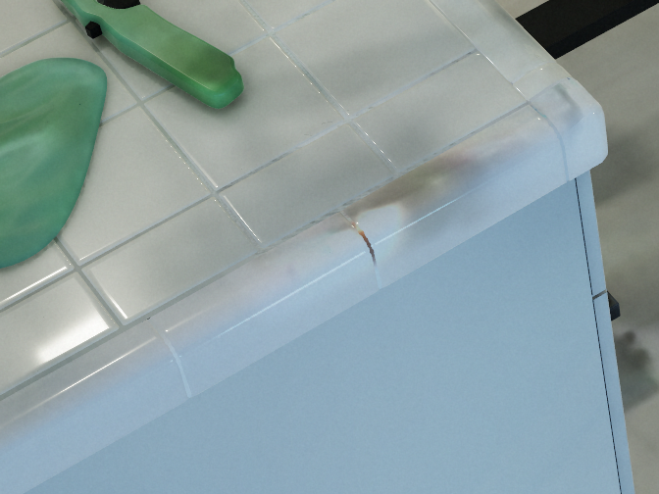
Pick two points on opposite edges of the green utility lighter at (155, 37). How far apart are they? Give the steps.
True span ≈ 3.8 cm
Edges: (141, 64), (166, 20)
Apparent span = √((166 − 141)² + (64 − 20)²) = 51 px
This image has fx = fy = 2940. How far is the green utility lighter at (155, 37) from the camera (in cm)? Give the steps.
Distance = focal length × true span ÷ apparent span = 2940 × 3.8 ÷ 51 = 219.1 cm
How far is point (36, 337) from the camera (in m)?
2.014
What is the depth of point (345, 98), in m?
2.119
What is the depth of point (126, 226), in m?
2.067
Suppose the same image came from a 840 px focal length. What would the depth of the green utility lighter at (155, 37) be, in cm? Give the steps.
Distance = focal length × true span ÷ apparent span = 840 × 3.8 ÷ 51 = 62.6 cm
